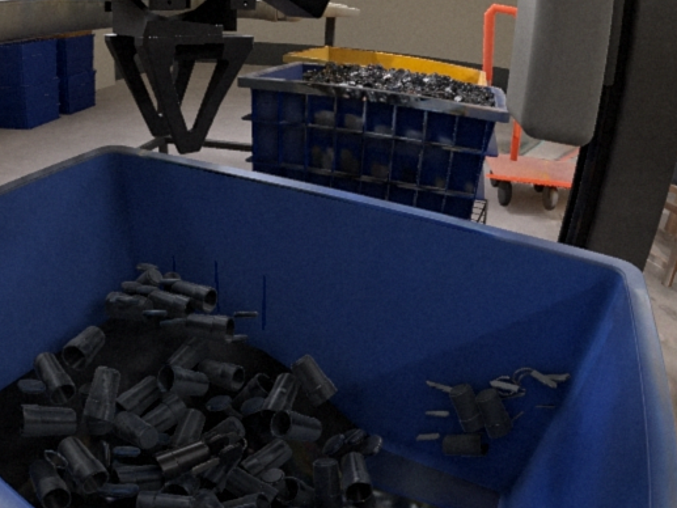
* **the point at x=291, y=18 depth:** 0.986 m
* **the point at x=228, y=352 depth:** 0.555 m
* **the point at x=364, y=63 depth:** 1.688 m
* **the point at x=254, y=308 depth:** 0.547 m
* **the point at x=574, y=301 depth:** 0.400 m
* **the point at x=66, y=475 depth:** 0.354 m
